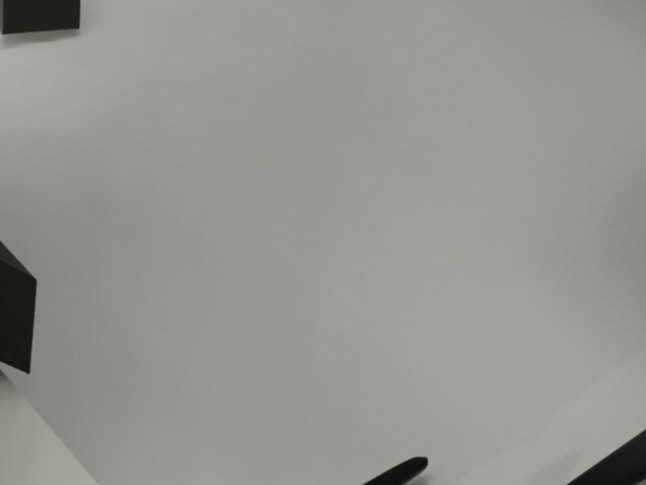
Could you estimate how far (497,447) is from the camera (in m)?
1.865

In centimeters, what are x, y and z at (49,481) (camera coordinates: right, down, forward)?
(-11.3, 9.8, 168.2)

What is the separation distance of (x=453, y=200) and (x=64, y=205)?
189 mm

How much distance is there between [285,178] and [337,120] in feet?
0.166

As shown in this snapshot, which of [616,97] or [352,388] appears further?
[616,97]

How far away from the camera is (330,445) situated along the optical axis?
73.15 inches

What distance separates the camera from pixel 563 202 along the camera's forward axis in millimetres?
1986

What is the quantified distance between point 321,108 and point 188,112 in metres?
0.066

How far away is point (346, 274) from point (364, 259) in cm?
1.4

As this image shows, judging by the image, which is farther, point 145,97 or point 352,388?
point 145,97

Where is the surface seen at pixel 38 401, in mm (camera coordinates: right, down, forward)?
(-130, 73, 1863)

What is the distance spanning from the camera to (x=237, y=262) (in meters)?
1.938

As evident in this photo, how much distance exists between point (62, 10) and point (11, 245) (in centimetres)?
15.2

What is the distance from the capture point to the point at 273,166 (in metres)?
1.988

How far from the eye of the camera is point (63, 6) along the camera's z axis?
6.657 ft

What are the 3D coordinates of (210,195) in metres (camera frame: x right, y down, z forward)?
(-0.054, -0.022, 1.970)

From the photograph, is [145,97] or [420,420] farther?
[145,97]

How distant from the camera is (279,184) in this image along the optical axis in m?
1.979

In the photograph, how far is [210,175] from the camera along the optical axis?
1.980 m

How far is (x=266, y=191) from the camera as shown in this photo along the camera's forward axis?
1.975 metres

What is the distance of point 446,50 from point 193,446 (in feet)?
1.006
